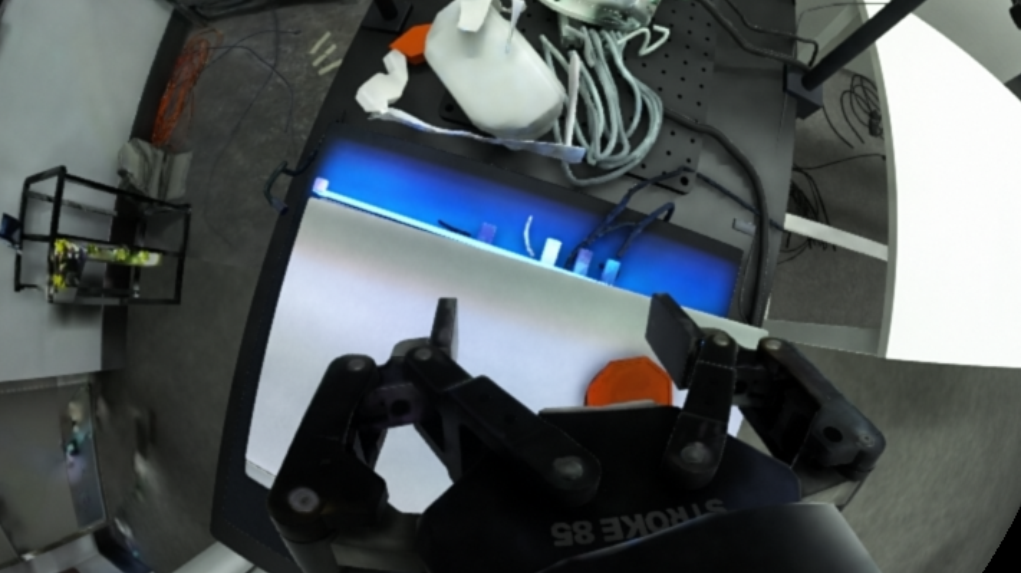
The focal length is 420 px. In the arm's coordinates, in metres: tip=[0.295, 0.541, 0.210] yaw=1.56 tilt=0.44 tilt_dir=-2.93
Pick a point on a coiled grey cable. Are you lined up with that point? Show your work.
Coiled grey cable: at (616, 122)
Where the gripper would land: (540, 300)
Gap right in the picture ≈ 0.089 m
Gap up in the picture ≈ 0.177 m
Picture right, in the arm's axes = (cos(yaw), sin(yaw)) = (cos(1.56), sin(1.56)) = (0.011, 1.000)
Picture up, in the arm's axes = (-sin(yaw), cos(yaw)) = (-1.000, 0.011)
Move = gap right * picture right + gap up * picture up = 0.089 * (0.011, 1.000) + 0.177 * (-1.000, 0.011) = (-0.176, 0.091) m
New position = tip + move = (0.295, 0.541) + (-0.176, 0.091) = (0.119, 0.632) m
Length of the move = sqrt((-0.176)^2 + 0.091^2) = 0.198 m
Lined up (within 0.02 m)? 0.198 >= 0.02, so no
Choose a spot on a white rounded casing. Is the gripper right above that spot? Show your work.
White rounded casing: at (497, 73)
Where the gripper would land: (540, 300)
Gap right in the picture ≈ -0.031 m
Gap up in the picture ≈ 0.206 m
Picture right, in the arm's axes = (cos(yaw), sin(yaw)) = (cos(1.56), sin(1.56)) = (0.011, 1.000)
Picture up, in the arm's axes = (-sin(yaw), cos(yaw)) = (-1.000, 0.011)
Move = gap right * picture right + gap up * picture up = -0.031 * (0.011, 1.000) + 0.206 * (-1.000, 0.011) = (-0.206, -0.029) m
New position = tip + move = (0.295, 0.541) + (-0.206, -0.029) = (0.089, 0.512) m
Length of the move = sqrt((-0.206)^2 + (-0.029)^2) = 0.208 m
Lined up (within 0.02 m)? 0.208 >= 0.02, so no
